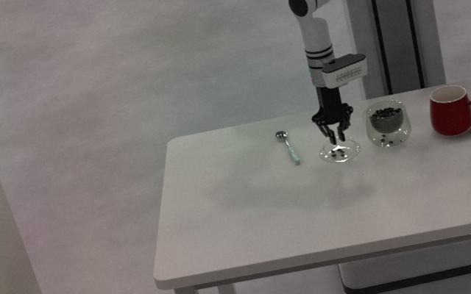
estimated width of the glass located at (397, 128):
0.10 m
